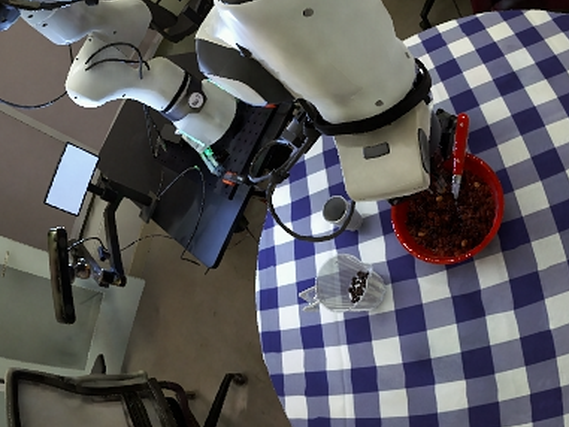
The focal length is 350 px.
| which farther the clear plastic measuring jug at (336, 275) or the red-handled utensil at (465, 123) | clear plastic measuring jug |
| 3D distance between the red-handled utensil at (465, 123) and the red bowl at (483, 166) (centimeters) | 6.4 |
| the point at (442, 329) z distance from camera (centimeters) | 44.2 |
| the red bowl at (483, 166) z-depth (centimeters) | 42.1 |
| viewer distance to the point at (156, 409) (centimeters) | 110.1 |
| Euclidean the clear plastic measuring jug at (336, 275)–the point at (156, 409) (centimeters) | 101.3 |
